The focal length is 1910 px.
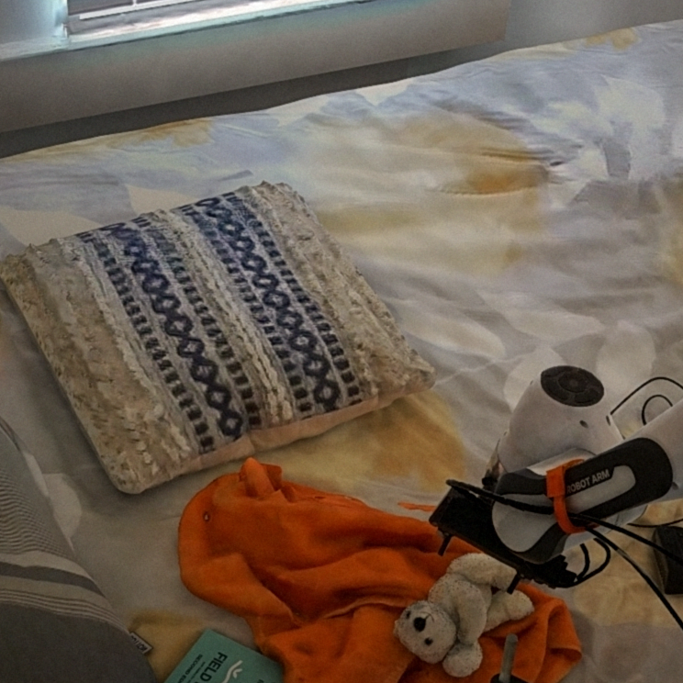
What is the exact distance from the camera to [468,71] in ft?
11.03

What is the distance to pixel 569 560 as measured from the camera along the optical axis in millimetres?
2469

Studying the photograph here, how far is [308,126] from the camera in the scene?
10.369 feet

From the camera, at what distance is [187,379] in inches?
100.76

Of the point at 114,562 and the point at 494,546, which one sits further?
the point at 114,562

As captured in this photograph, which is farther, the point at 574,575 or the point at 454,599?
the point at 454,599

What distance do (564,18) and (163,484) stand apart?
1.80 metres

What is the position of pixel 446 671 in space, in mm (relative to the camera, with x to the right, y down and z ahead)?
(124, 391, 2257)

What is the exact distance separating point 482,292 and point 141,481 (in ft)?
2.22

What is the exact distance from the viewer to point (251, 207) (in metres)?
2.82

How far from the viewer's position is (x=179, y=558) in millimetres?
2440

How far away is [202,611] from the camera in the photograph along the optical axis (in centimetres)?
237.9

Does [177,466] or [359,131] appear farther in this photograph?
[359,131]

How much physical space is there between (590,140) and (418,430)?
0.75 m

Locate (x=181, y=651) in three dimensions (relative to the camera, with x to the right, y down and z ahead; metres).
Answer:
(-0.195, 0.378, 2.323)

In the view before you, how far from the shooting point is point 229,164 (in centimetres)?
304.0

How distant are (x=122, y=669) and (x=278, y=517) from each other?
0.30 meters
